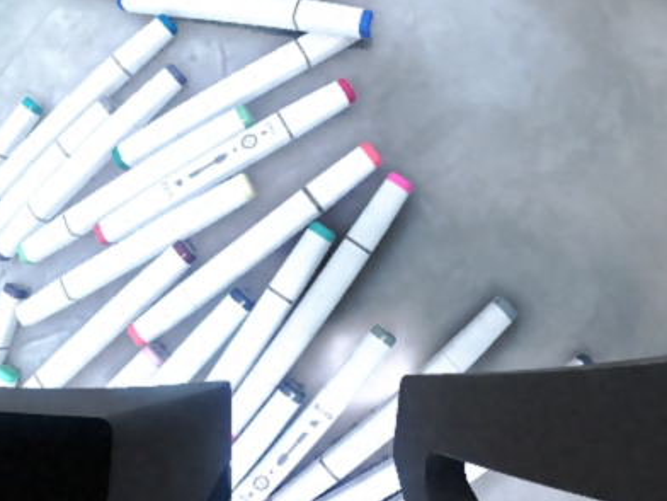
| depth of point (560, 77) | 25.5 cm |
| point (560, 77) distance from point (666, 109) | 6.8 cm |
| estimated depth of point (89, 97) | 25.8 cm |
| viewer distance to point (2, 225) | 25.8 cm |
